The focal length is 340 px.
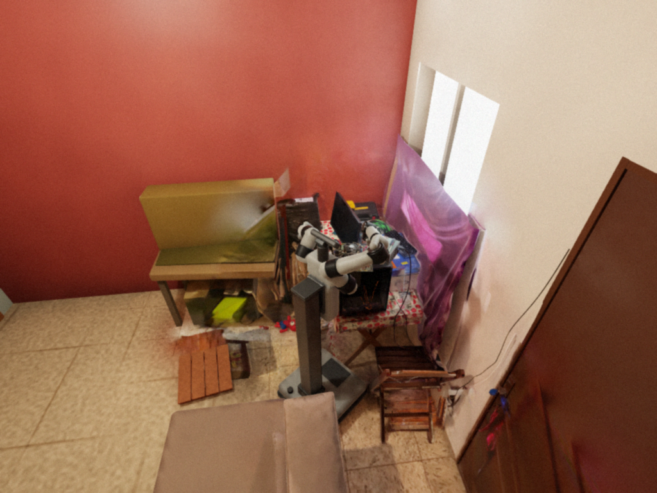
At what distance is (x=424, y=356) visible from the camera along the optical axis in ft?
7.658

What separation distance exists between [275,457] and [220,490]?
299mm

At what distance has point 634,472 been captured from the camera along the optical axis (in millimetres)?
991

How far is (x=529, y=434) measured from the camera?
1.452 m

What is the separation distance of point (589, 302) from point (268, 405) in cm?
172.2

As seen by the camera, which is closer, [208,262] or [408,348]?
[408,348]

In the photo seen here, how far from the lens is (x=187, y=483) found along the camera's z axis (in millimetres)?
1727

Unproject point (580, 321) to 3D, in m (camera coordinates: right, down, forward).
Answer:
(0.848, 0.254, 1.140)

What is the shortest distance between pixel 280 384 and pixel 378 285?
101.5 centimetres

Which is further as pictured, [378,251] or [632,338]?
[378,251]

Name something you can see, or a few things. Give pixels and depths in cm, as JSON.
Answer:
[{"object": "black monitor", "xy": [344, 219], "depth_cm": 245.5}, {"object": "wooden slatted platform", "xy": [197, 371], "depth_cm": 267.4}, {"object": "brown wooden chair", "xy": [408, 369], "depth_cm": 228.0}]

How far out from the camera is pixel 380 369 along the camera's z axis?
228.9 cm

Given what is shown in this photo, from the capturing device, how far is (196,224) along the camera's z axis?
279.5 cm

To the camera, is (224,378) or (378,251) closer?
(378,251)

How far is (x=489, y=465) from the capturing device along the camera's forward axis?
1.807 metres

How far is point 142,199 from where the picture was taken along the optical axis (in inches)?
102.62

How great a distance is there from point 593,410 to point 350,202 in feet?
7.085

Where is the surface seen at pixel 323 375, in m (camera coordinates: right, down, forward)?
(-0.040, 0.952, 2.496)
